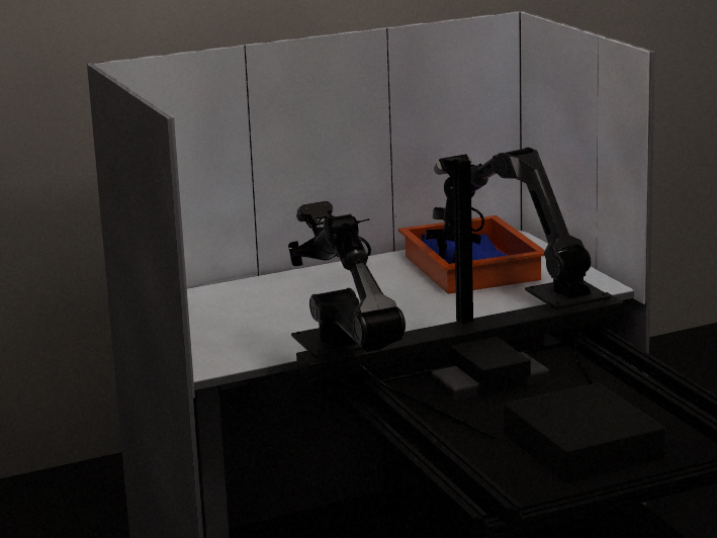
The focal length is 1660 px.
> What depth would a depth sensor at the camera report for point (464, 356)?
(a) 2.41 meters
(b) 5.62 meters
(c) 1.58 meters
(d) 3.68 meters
(d)
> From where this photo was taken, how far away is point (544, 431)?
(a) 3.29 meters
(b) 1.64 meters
(a)
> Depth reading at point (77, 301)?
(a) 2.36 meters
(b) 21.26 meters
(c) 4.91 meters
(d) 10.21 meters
(c)
